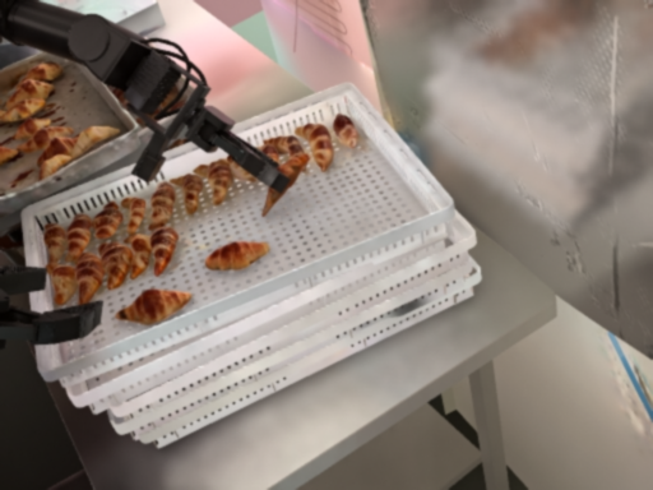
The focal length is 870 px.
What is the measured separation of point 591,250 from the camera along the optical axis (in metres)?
1.247

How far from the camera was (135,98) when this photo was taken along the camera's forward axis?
4.332 feet

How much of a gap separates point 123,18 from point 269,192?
3.784ft

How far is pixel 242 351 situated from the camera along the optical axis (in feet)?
4.103

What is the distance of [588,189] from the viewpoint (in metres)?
1.174

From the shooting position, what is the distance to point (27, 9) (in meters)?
1.377

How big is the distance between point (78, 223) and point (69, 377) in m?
0.313

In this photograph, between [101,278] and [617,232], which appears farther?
[101,278]

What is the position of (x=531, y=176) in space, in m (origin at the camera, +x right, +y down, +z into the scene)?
(0.306, -0.102, 1.295)

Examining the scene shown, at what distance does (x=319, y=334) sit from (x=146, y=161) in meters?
0.377

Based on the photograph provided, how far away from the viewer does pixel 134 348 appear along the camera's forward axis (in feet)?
3.923

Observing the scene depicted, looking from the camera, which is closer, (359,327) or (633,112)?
(633,112)

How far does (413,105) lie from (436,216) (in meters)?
0.393

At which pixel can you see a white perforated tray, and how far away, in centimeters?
(133, 342), 116.9 centimeters

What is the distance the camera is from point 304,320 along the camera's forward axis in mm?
1266

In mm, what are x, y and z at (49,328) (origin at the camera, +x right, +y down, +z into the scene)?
(-279, 84, 871)

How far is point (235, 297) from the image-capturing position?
1.182m

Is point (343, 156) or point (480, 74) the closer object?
point (480, 74)

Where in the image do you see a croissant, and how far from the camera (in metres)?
[293, 171], 1.327 metres
